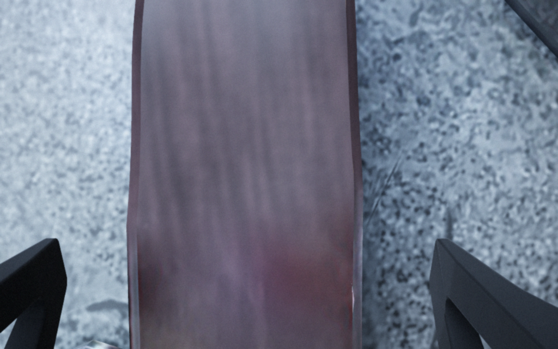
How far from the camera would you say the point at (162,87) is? 0.180 metres
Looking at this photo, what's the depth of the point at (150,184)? 0.182 metres
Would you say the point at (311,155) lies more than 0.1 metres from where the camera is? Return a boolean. true
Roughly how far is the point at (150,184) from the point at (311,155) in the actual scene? 0.046 metres
